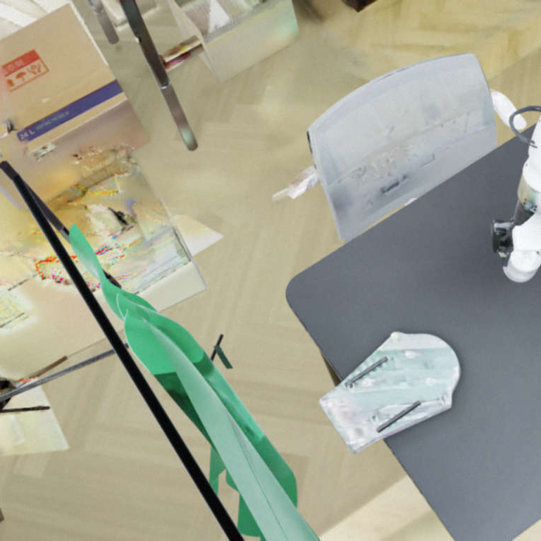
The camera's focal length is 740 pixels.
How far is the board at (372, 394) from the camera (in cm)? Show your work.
Actual span ~ 28.0 cm
Edge pixels: (327, 417), (455, 353)
Apparent span = sqrt((455 - 327)**2 + (417 - 353)**2) = 143 px
Depth = focal length * actual span / apparent span = 740 * 28.0 / 143 = 144.9 cm
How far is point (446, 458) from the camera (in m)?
1.374
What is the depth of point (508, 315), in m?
1.496
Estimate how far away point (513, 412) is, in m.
1.399
